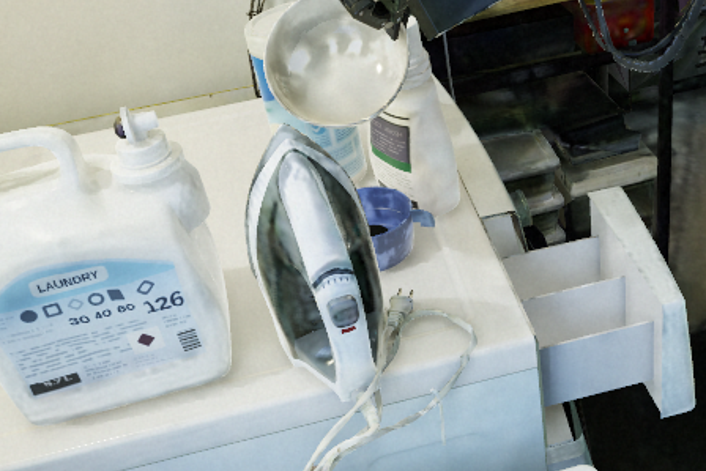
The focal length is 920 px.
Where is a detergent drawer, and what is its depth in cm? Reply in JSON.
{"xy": [615, 284], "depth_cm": 101.9}
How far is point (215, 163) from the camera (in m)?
1.251
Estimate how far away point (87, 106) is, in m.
1.454
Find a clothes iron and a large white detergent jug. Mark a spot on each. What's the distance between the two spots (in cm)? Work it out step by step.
Clothes iron: pixel (301, 276), depth ≈ 79.4 cm
Large white detergent jug: pixel (63, 312), depth ≈ 79.2 cm
Offset across the image ≈ 20.8 cm
Depth offset = 79.4 − 79.2 = 0.2 cm
Total distance = √(offset across the image² + depth offset²) = √(20.8² + 0.2²) = 20.8 cm
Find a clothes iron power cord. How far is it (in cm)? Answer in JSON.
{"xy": [471, 347], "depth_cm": 88.1}
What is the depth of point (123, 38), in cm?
141.3
